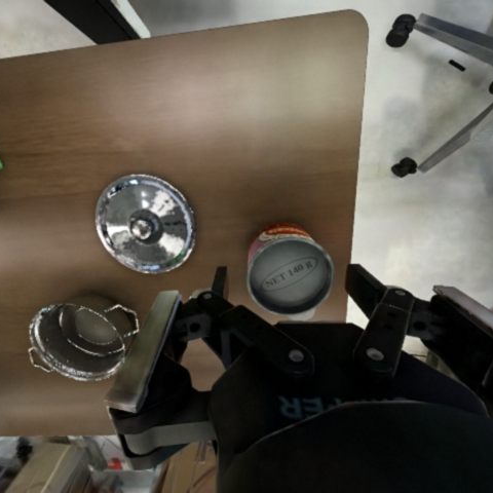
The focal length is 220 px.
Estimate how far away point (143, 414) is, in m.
0.062
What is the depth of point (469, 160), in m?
0.811
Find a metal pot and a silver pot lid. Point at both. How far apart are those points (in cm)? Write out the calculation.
Metal pot: pixel (97, 342), depth ≈ 26.3 cm
Silver pot lid: pixel (157, 239), depth ≈ 21.6 cm
Offset across the image ≈ 15.1 cm
Depth offset = 26.3 - 21.6 = 4.7 cm
Distance = √(offset across the image² + depth offset²) = √(15.1² + 4.7²) = 15.8 cm
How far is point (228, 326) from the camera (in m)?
0.092
